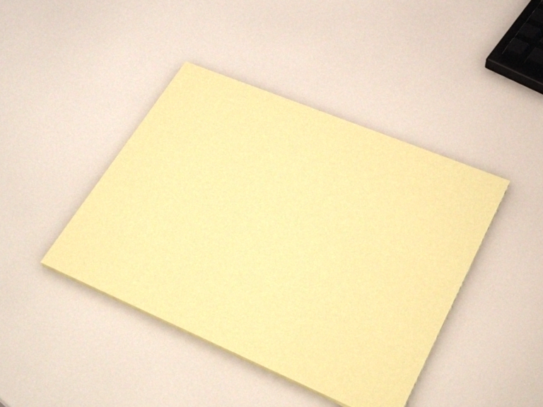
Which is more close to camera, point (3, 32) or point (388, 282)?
point (388, 282)
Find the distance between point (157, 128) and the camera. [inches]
30.2 in
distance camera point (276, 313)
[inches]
26.5 in
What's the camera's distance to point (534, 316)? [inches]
26.3 in
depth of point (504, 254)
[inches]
27.3 in
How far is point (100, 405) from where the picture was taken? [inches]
25.7 in
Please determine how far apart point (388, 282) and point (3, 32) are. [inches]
16.1 in
